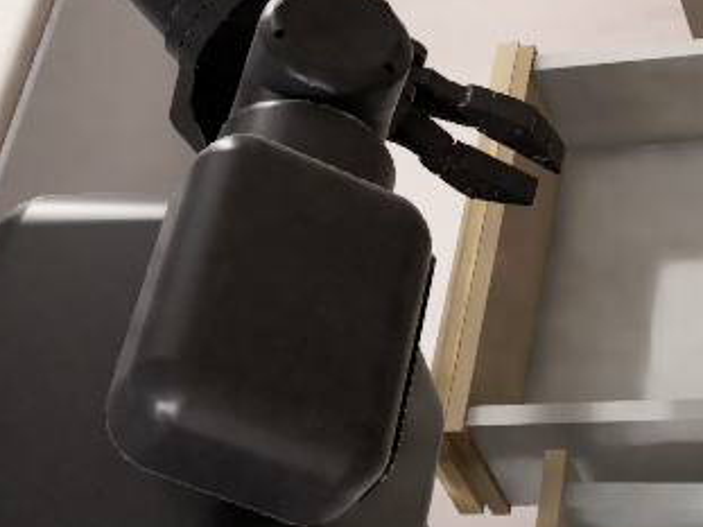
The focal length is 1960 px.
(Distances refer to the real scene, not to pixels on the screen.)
the spot at <701, 435> distance from the spot at <163, 78>:
1.32 m
the spot at <654, 105> vs the spot at <701, 435> nearer:
the spot at <701, 435>
the spot at <595, 385> distance from viewpoint:
1.65 m
the spot at <163, 78> observed depth:
2.63 m
the spot at <672, 439> z-depth:
1.49 m
the spot at <55, 367> distance from lens:
0.93 m
the spot at <111, 453> depth value:
0.89 m
dist the spot at <672, 439> to the spot at <595, 385>:
0.17 m
